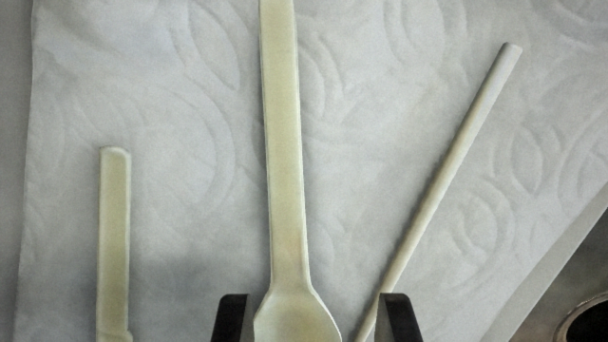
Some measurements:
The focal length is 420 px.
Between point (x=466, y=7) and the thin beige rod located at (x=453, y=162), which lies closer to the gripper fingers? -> thin beige rod located at (x=453, y=162)
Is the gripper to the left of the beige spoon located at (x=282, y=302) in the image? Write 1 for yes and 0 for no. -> 0
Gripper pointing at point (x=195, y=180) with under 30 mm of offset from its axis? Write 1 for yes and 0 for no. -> 0
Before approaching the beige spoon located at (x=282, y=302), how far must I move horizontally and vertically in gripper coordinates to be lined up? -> 10 mm to the left, 29 mm down
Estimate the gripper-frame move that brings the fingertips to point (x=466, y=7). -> 41 mm to the right, 72 mm up, 38 mm forward
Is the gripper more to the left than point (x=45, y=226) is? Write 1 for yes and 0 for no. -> 0
